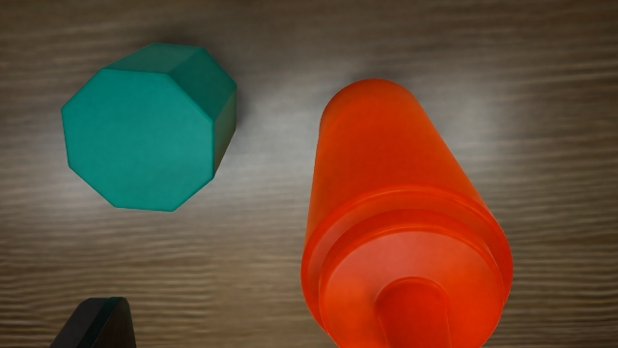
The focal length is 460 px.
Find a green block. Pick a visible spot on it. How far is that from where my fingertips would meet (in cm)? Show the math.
Where the fingertips would meet: at (390, 299), depth ≈ 8.7 cm
Green block: at (141, 131), depth ≈ 11.5 cm
Forward = object depth - fingertip depth = 11.5 - 8.7 = 2.8 cm
Right of the fingertips ≈ -5.7 cm
Down from the fingertips ≈ -3.4 cm
Distance = √(forward² + right² + down²) = √(2.8² + (-5.7)² + (-3.4)²) = 7.2 cm
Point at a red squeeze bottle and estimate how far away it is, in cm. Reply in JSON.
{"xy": [436, 245], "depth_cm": 6.6}
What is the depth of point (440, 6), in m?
0.141
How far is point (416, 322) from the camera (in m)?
0.061
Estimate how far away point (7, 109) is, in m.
0.155
